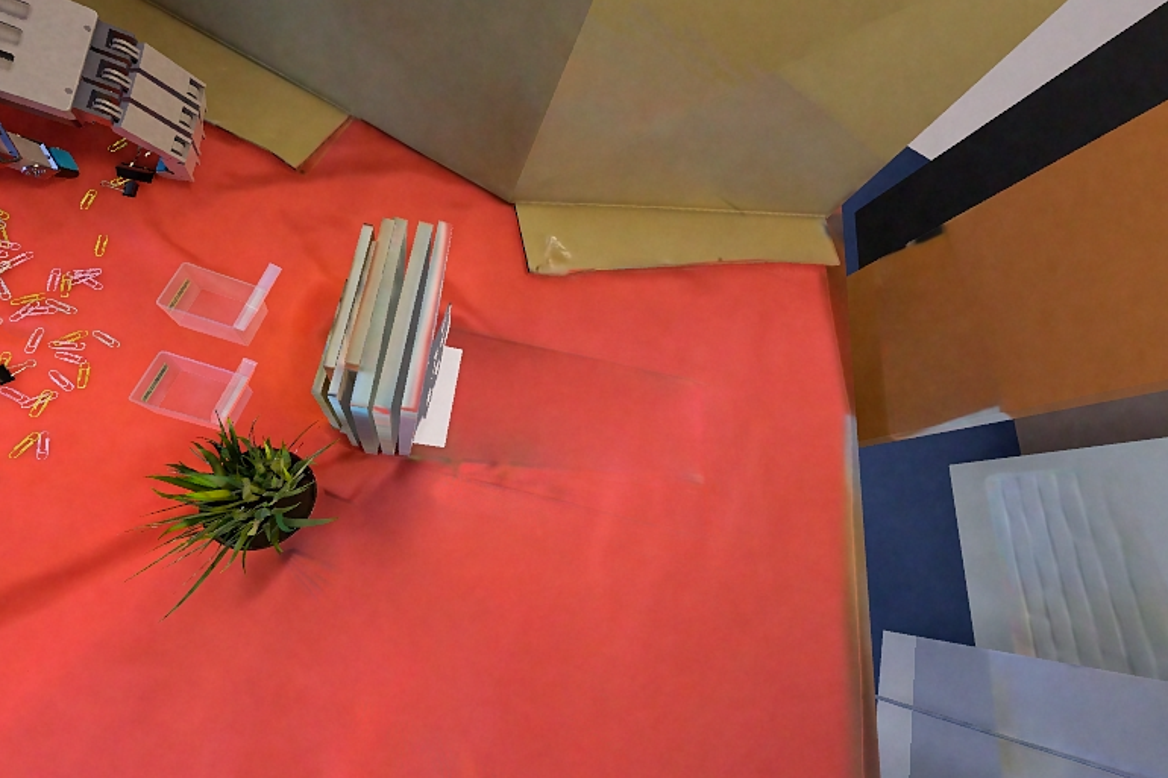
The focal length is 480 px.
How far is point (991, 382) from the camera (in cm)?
91.7
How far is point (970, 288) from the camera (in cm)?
101.4
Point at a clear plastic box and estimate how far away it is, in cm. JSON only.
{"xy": [167, 379], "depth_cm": 49.6}
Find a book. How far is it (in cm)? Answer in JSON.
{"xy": [379, 261], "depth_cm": 40.4}
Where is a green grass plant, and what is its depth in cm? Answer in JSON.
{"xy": [257, 486], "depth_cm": 42.1}
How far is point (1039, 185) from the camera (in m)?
0.951
